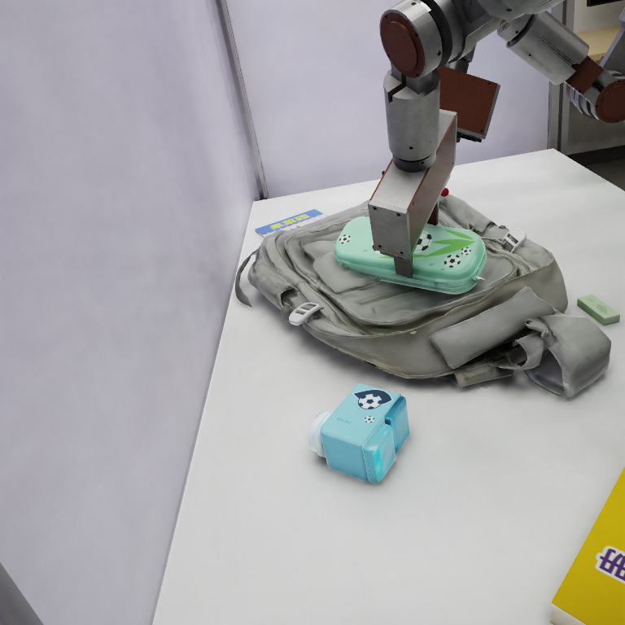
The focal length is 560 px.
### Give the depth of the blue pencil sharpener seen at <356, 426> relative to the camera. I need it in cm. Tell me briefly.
Maybe 51.4 centimetres.

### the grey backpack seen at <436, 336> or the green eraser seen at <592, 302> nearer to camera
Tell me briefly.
The grey backpack is nearer.

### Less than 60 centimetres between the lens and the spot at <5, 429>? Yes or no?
yes

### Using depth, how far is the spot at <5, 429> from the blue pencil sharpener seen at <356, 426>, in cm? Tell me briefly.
Close to 30.1 centimetres.

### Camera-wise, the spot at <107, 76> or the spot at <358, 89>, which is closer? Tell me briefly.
The spot at <107, 76> is nearer the lens.

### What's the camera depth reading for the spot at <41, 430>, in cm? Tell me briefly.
Depth: 32.7 centimetres.

